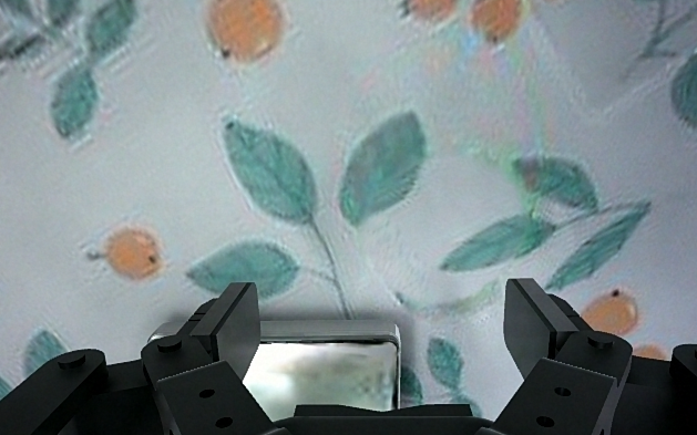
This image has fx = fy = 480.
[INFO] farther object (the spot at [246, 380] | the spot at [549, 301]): the spot at [246, 380]
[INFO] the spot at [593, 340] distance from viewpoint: 9.7 centimeters
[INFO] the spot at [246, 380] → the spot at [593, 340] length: 13.3 centimeters
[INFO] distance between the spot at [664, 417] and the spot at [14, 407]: 12.1 centimeters
